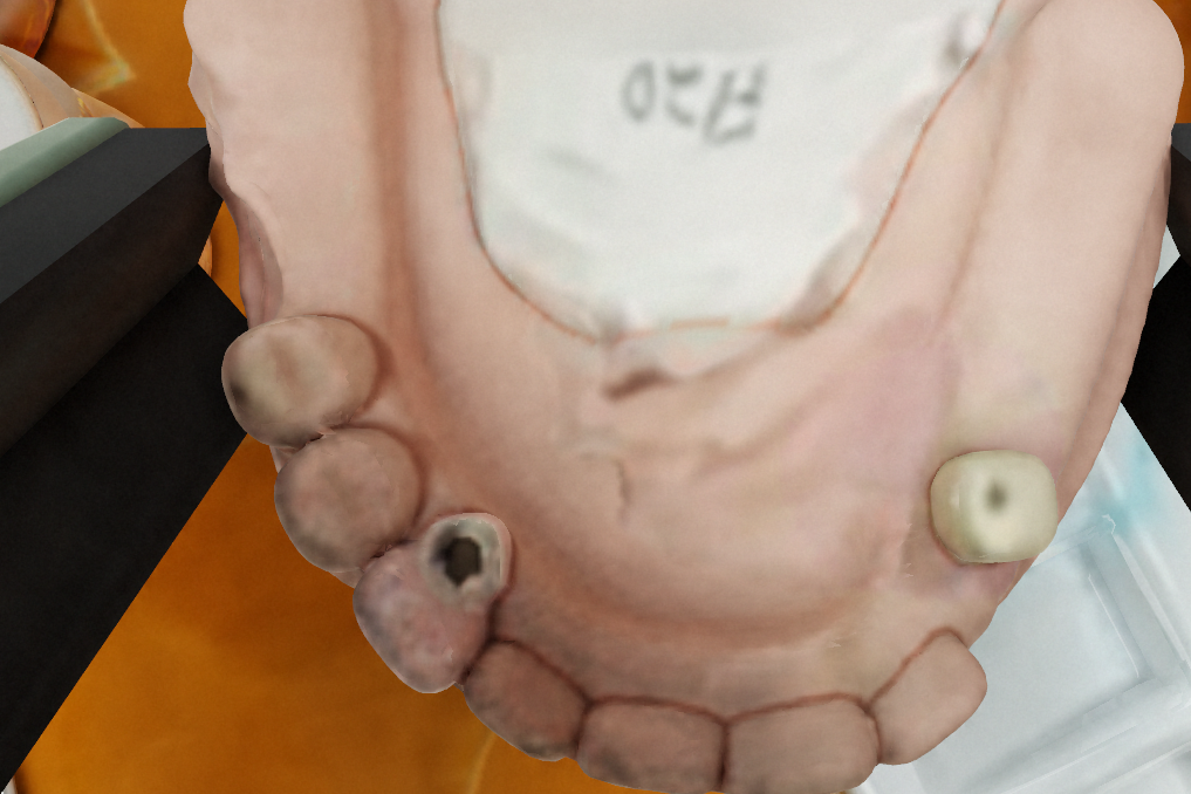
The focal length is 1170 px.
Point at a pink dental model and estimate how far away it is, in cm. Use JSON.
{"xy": [816, 389], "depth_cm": 7.7}
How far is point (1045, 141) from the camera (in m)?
0.077
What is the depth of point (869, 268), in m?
0.082
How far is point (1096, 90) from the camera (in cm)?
7.4
